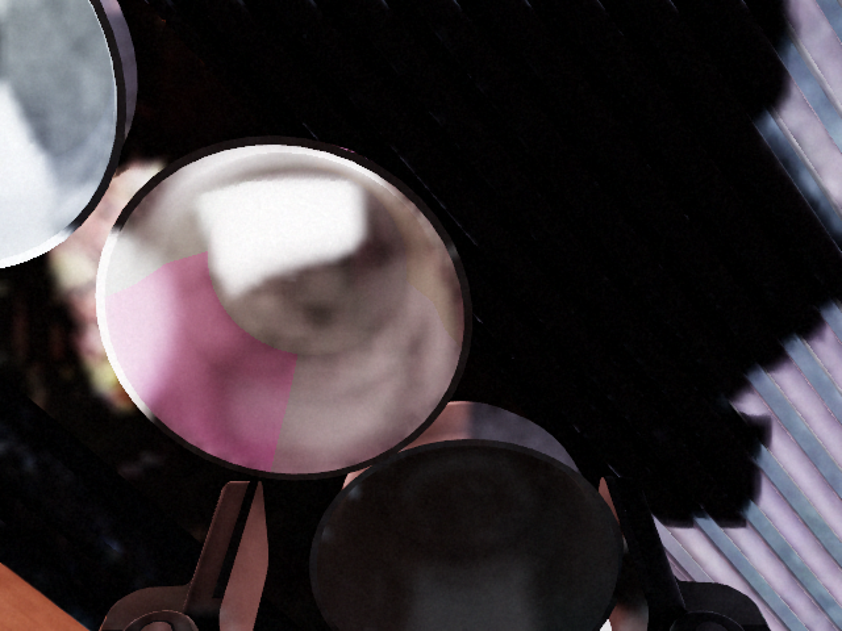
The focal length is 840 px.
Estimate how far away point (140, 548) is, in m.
0.19
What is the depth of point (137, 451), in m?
0.18
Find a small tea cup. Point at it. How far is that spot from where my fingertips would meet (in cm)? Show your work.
Where the fingertips would meet: at (430, 498), depth ≈ 17.4 cm
Small tea cup: at (247, 242), depth ≈ 15.3 cm
Forward = object depth − fingertip depth = 15.3 − 17.4 = -2.1 cm
Right of the fingertips ≈ -3.4 cm
Down from the fingertips ≈ -5.1 cm
Distance = √(forward² + right² + down²) = √((-2.1)² + (-3.4)² + (-5.1)²) = 6.5 cm
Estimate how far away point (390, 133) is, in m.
0.15
